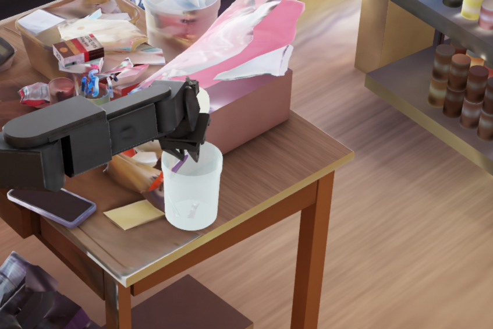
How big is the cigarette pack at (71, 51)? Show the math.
Physical size ≈ 9.6 cm
Edge pixels: (55, 56), (101, 44)
Size in pixels = √((101 − 55)² + (56 − 44)²) = 48 px
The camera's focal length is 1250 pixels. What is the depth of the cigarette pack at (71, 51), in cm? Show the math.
Distance = focal length × physical size / size in pixels = 1250 × 9.6 / 48 = 250.0 cm
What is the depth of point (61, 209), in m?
2.422
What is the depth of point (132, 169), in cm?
245.2
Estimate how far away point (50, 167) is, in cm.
199.5
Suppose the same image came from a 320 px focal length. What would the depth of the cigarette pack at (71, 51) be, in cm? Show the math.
Distance = focal length × physical size / size in pixels = 320 × 9.6 / 48 = 64.0 cm
